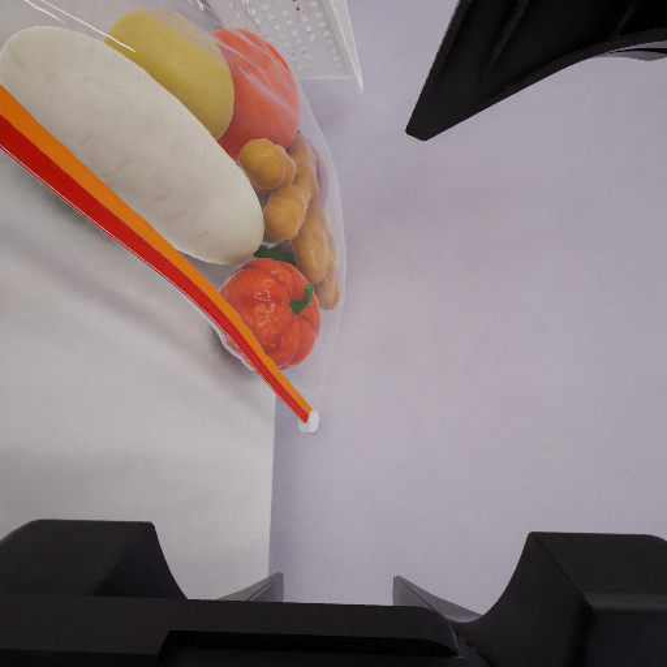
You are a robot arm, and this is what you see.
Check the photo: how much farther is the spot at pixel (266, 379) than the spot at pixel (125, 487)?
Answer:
Approximately 3.7 cm
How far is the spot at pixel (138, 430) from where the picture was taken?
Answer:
Approximately 14.9 cm
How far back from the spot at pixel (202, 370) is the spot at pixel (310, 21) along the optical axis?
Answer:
Approximately 9.8 cm
